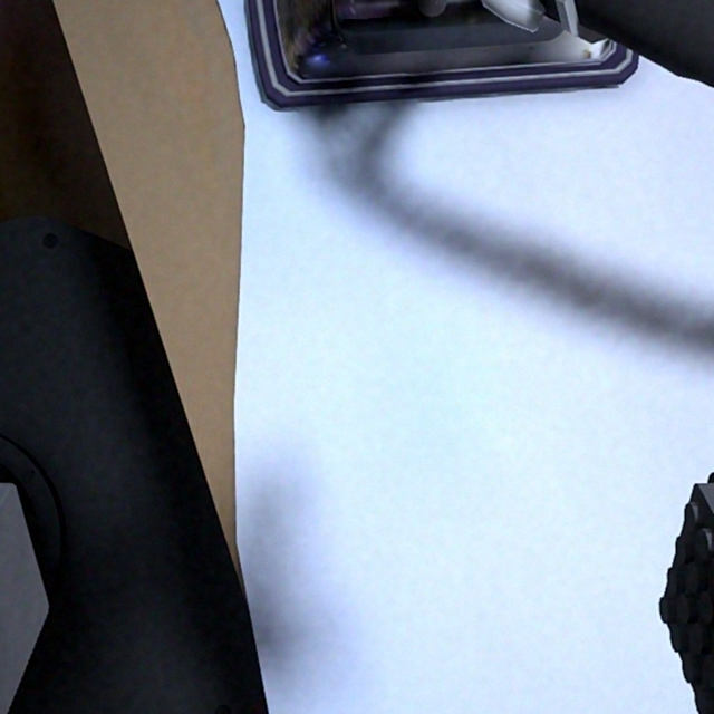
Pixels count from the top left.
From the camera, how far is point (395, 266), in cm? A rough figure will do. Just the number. 32
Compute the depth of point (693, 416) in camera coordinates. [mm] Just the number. 306
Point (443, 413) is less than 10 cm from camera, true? no
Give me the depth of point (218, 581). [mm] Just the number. 660
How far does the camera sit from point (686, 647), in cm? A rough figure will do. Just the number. 9
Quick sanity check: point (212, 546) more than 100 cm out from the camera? no
